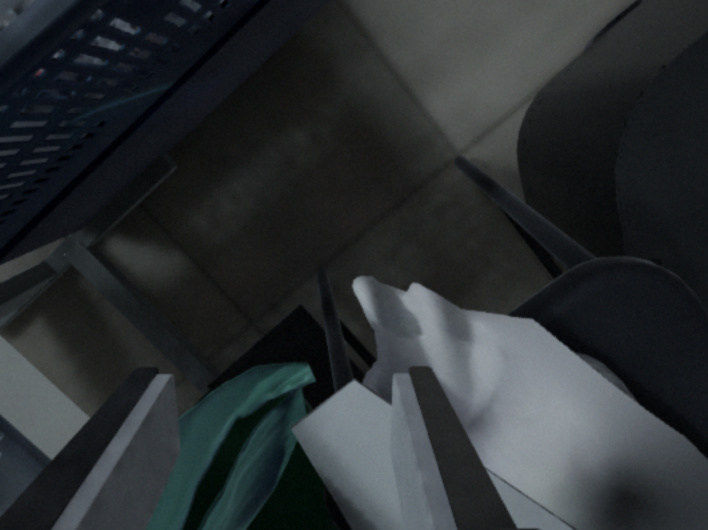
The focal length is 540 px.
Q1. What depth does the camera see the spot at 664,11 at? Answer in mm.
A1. 606 millimetres.

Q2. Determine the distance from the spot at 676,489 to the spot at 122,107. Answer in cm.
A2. 53.7 centimetres.

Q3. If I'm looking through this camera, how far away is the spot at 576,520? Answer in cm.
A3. 32.4 centimetres.

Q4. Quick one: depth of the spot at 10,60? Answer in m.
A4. 0.289 metres.

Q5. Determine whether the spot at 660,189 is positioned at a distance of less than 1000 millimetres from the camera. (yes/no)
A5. Yes.

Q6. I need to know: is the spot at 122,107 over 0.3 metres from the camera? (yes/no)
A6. Yes.

